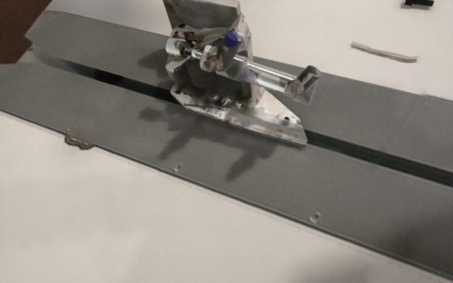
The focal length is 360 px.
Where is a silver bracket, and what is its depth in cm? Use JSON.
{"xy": [211, 68], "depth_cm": 23.4}
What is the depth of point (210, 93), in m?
0.318
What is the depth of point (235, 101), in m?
0.310
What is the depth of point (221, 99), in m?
0.313
